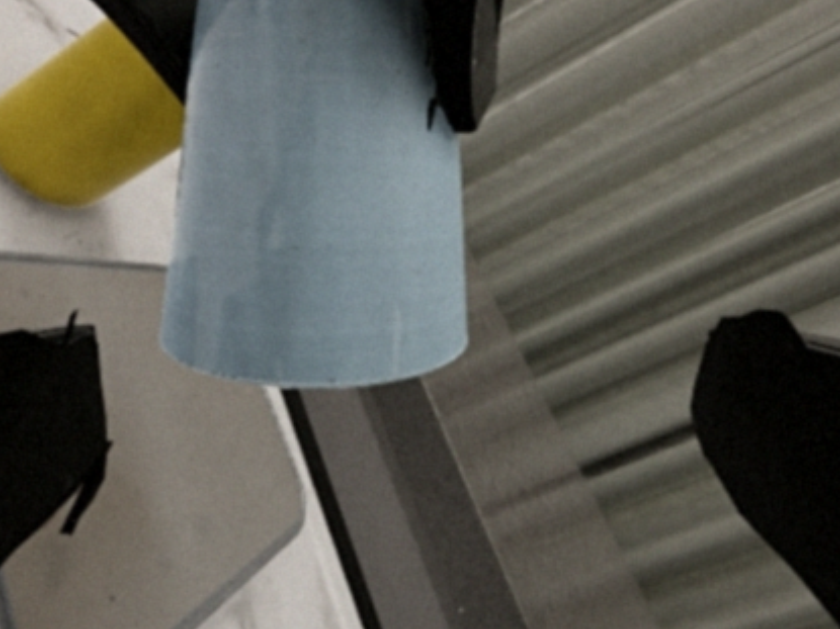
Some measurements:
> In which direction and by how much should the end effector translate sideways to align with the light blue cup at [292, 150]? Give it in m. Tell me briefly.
Just about 0.020 m left.
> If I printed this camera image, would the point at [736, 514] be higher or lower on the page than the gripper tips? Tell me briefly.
In the camera image, the point at [736, 514] appears lower than the gripper tips.
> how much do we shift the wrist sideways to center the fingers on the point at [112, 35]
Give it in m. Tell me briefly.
0.118 m left or so.
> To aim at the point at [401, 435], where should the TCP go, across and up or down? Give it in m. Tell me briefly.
The move is 0.003 m right and 0.124 m down.
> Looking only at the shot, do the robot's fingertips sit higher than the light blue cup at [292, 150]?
No.
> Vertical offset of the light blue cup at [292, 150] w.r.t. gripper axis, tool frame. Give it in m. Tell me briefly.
Jog 0.040 m up.
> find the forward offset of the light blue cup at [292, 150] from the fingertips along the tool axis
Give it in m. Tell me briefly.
Around 0.013 m to go.
